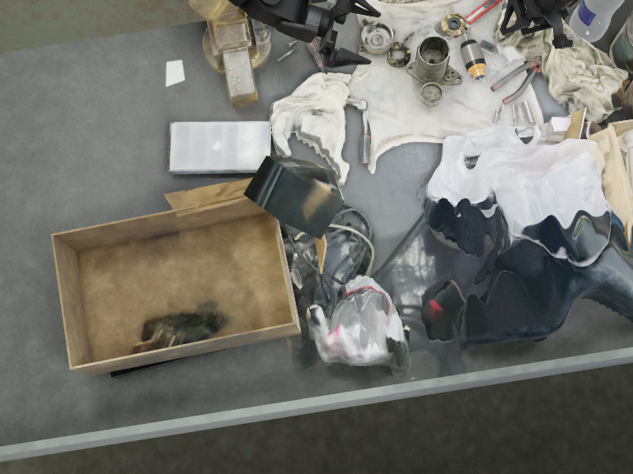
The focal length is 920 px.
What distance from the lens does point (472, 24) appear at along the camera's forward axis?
78.18 inches

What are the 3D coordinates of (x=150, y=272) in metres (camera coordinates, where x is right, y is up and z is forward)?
(-0.335, -0.072, 1.855)

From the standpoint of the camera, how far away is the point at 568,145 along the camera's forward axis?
1770 millimetres

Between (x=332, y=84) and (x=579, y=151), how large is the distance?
1.738 ft

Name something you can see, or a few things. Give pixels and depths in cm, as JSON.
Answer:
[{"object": "white plastic bag", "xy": [528, 177], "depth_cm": 174.3}, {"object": "cardboard box", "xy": [138, 276], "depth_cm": 185.4}, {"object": "dark brush holder", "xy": [390, 55], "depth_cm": 196.0}, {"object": "grey metal motor housing", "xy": [433, 58], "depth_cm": 187.8}, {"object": "white rag", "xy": [328, 95], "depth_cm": 192.6}]

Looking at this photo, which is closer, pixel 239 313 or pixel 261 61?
pixel 239 313

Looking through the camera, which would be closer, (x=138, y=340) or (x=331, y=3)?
(x=331, y=3)

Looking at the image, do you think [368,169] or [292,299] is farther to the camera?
[368,169]

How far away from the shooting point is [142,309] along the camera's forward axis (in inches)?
72.38

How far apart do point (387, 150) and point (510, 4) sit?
1.264ft

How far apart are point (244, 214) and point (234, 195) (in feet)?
0.360

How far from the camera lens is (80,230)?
5.691 ft

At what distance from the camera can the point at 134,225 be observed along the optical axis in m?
1.772

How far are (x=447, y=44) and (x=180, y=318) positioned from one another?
76.1 centimetres

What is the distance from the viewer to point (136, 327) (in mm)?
1831

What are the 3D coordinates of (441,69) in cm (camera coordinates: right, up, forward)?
(25.2, 33.8, 184.8)

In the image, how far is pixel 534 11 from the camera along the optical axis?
172.5 cm

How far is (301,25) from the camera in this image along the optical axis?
174.8 centimetres
